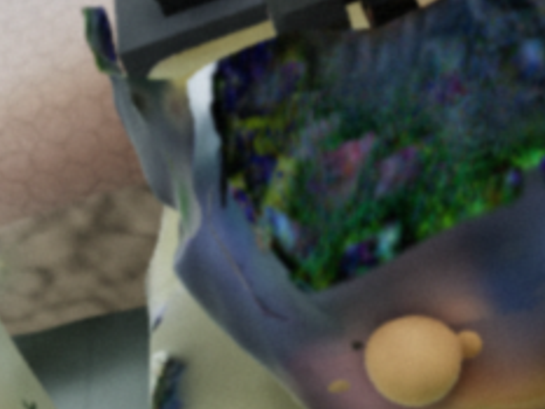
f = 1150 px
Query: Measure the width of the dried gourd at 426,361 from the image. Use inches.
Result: approx. 1.4 in
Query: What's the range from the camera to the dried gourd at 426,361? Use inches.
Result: approx. 16.4 in
